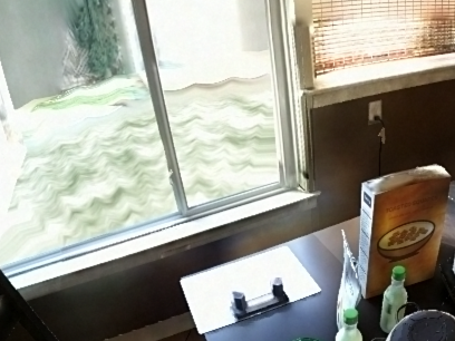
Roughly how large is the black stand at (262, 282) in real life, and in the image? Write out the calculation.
True size ≈ 30.0 cm
Edges: (189, 307), (304, 269)
Size in the image = √((304 - 189)² + (307 - 269)²) = 121 px
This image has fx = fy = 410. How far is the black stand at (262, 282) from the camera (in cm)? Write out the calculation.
Distance = focal length × true size / size in the image = 410 × 30.0 / 121 = 101.7 cm
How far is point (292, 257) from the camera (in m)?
1.06
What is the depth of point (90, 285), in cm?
150.5
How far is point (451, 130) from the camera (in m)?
2.00
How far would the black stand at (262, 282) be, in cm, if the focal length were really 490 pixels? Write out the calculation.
Distance = focal length × true size / size in the image = 490 × 30.0 / 121 = 121.5 cm
